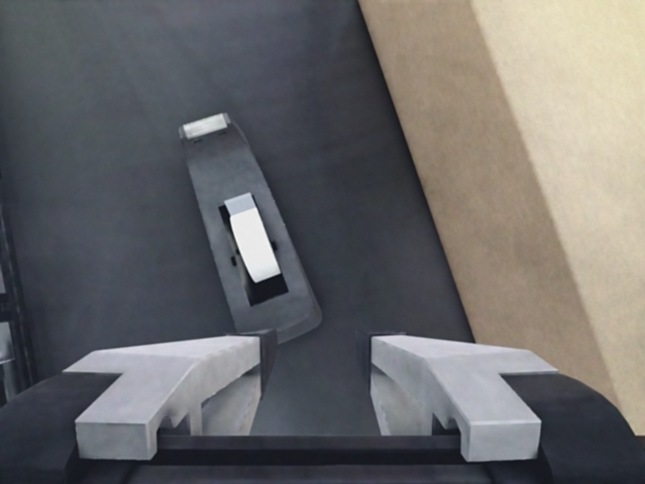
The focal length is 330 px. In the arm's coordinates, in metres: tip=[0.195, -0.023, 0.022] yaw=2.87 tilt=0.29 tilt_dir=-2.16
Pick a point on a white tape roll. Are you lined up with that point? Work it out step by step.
White tape roll: pixel (245, 211)
Where the gripper would land: (307, 318)
Error right in the picture ≈ -0.044 m
Error up in the picture ≈ 0.073 m
Picture right, in the arm's axes = (cos(yaw), sin(yaw)) = (cos(2.87), sin(2.87)) = (-0.963, 0.268)
Picture up, in the arm's axes = (-sin(yaw), cos(yaw)) = (-0.268, -0.963)
Move = error right × picture right + error up × picture up = -0.044 × (-0.963, 0.268) + 0.073 × (-0.268, -0.963) = (0.023, -0.082) m
Target = tip + move = (0.195, -0.023) + (0.023, -0.082) = (0.218, -0.105) m
Distance to move = √(0.023² + (-0.082)²) = 0.085 m
Lined up (within 0.02 m)? 0.085 ≥ 0.02, so no
